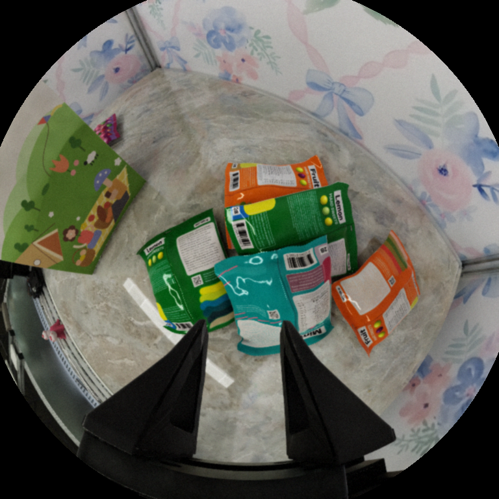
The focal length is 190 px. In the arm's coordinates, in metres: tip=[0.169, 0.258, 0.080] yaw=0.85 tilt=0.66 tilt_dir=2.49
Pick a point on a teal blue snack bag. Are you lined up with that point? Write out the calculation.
Teal blue snack bag: pixel (283, 273)
Spot straight below the gripper: (250, 305)
Offset right in the picture ≈ 0.033 m
Offset up in the picture ≈ 0.035 m
Picture right, in the arm's axes = (cos(yaw), sin(yaw)) = (cos(0.85), sin(0.85)) = (0.660, 0.751)
Picture up, in the arm's axes = (-sin(yaw), cos(yaw)) = (-0.751, 0.660)
Move = offset right × picture right + offset up × picture up = 0.033 × (0.660, 0.751) + 0.035 × (-0.751, 0.660) = (-0.005, 0.048) m
Goal = tip + move = (0.169, 0.258) + (-0.005, 0.048) = (0.164, 0.306) m
Distance to move = √((-0.005)² + 0.048²) = 0.048 m
Lined up (within 0.02 m)? 0.048 ≥ 0.02, so no
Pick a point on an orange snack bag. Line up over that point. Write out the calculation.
Orange snack bag: pixel (379, 293)
Spot straight below the gripper: (250, 305)
Offset right in the picture ≈ 0.173 m
Offset up in the picture ≈ 0.007 m
Picture right, in the arm's axes = (cos(yaw), sin(yaw)) = (cos(0.85), sin(0.85)) = (0.660, 0.751)
Picture up, in the arm's axes = (-sin(yaw), cos(yaw)) = (-0.751, 0.660)
Move = offset right × picture right + offset up × picture up = 0.173 × (0.660, 0.751) + 0.007 × (-0.751, 0.660) = (0.109, 0.135) m
Goal = tip + move = (0.169, 0.258) + (0.109, 0.135) = (0.278, 0.393) m
Distance to move = √(0.109² + 0.135²) = 0.174 m
Lined up before the move (within 0.02 m)? 0.174 ≥ 0.02, so no
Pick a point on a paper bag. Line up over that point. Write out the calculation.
Paper bag: pixel (74, 175)
Spot straight below the gripper: (250, 305)
Offset right in the picture ≈ -0.225 m
Offset up in the picture ≈ 0.143 m
Picture right, in the arm's axes = (cos(yaw), sin(yaw)) = (cos(0.85), sin(0.85)) = (0.660, 0.751)
Picture up, in the arm's axes = (-sin(yaw), cos(yaw)) = (-0.751, 0.660)
Move = offset right × picture right + offset up × picture up = -0.225 × (0.660, 0.751) + 0.143 × (-0.751, 0.660) = (-0.256, -0.075) m
Goal = tip + move = (0.169, 0.258) + (-0.256, -0.075) = (-0.087, 0.183) m
Distance to move = √((-0.256)² + (-0.075)²) = 0.267 m
Lined up before the move (within 0.02 m)? 0.267 ≥ 0.02, so no
